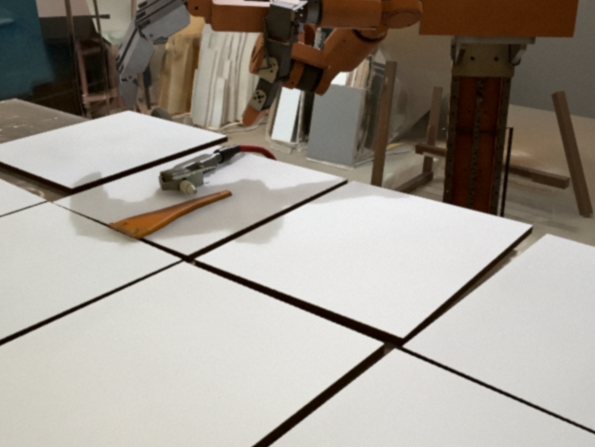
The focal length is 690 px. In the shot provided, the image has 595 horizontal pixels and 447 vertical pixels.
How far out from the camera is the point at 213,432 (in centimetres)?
48.5

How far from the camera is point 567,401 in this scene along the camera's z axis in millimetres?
503

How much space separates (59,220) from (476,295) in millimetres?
494

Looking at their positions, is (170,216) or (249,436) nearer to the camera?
(249,436)

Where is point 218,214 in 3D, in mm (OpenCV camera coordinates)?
(-95, -10, 837)

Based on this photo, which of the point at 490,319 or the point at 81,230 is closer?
the point at 490,319

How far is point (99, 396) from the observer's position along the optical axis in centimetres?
52.5

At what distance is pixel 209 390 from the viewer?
52.8 centimetres

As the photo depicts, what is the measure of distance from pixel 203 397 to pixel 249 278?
0.187m

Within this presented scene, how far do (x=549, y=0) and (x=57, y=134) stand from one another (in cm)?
92.4

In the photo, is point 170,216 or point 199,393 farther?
point 170,216

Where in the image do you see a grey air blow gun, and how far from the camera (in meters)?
(181,173), 0.916 meters

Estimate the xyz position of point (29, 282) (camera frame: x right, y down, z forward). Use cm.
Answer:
(-26.5, 5.9, 69.2)

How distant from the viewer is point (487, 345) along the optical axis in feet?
1.876

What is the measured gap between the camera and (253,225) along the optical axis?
0.812m

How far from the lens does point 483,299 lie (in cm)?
64.0

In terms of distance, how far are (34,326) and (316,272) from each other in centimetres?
26.6

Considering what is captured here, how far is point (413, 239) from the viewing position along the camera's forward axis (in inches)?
29.97
